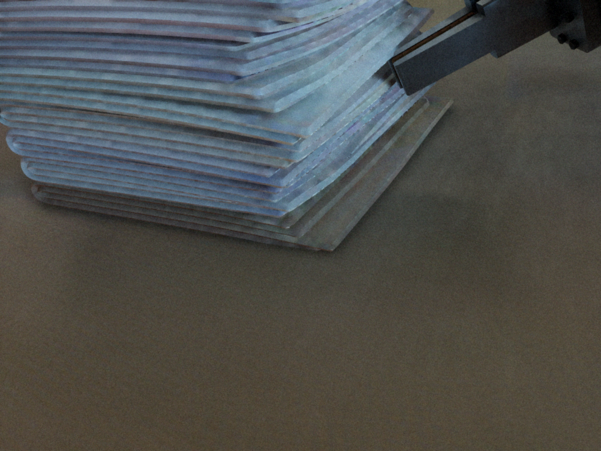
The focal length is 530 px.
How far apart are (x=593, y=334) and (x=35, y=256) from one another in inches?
8.23

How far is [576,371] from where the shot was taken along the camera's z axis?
154 millimetres

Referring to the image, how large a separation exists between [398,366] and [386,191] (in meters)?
0.10

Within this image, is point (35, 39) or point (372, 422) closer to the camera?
point (372, 422)

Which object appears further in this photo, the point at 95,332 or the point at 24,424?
the point at 95,332

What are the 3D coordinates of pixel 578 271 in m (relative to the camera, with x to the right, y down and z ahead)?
(0.100, 0.016, 0.188)

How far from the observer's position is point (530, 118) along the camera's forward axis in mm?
287

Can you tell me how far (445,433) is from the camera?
0.464 ft

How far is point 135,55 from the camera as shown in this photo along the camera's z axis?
17.7cm

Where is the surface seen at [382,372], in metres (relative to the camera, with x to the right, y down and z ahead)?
(0.025, 0.044, 0.159)

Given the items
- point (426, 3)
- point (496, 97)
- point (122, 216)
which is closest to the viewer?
point (122, 216)

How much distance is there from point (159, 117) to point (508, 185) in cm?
15.3

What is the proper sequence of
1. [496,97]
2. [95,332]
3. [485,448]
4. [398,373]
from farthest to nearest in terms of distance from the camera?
1. [496,97]
2. [95,332]
3. [398,373]
4. [485,448]

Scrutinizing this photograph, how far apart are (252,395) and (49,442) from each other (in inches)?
2.26

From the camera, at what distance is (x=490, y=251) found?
0.20 metres

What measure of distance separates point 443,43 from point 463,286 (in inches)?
3.92

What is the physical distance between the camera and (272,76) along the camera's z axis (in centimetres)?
17.4

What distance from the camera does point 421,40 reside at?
0.22 meters

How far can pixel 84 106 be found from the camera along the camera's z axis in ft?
0.65

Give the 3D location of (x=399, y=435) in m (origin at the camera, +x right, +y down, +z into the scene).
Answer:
(0.027, 0.057, 0.142)

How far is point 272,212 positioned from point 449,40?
101 mm

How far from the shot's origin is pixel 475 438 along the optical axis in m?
0.14

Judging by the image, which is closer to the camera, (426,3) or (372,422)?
(372,422)
